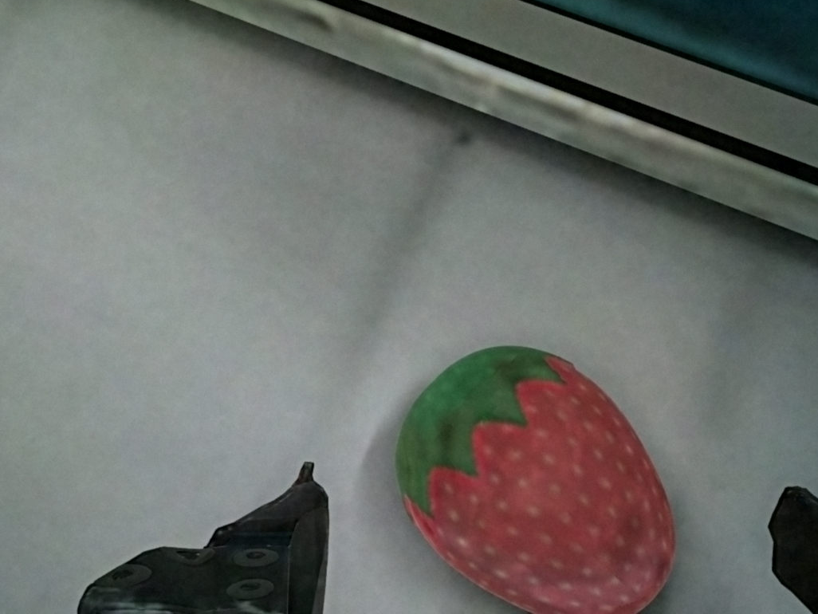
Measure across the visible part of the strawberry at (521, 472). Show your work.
Physical span ≈ 6.0 cm
Edges: (431, 382), (650, 601)
Apparent span = √((650 - 431)² + (601 - 382)²) = 310 px
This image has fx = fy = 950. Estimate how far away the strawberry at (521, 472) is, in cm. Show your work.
Distance = focal length · physical span / apparent span = 950 · 6.0 / 310 = 18.4 cm
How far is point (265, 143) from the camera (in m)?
0.255
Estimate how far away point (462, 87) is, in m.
0.233
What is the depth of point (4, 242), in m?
0.250
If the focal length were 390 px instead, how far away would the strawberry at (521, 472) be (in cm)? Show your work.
Distance = focal length · physical span / apparent span = 390 · 6.0 / 310 = 7.5 cm
